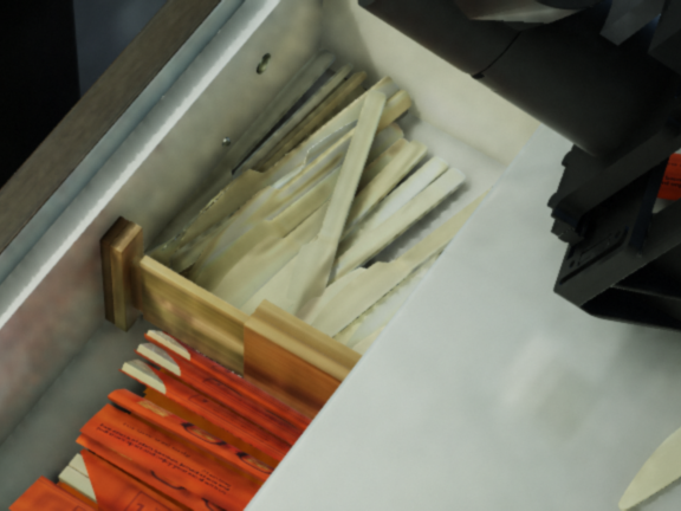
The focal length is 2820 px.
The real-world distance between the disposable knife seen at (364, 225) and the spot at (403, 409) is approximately 0.23 m.
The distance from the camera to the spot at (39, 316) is 1.19 m.
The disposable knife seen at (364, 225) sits 1.28 m from the camera.
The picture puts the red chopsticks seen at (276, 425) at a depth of 1.19 m.
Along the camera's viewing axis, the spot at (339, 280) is 1.26 m out.
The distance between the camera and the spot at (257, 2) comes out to 1.25 m.
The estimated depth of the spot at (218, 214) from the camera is 1.26 m.
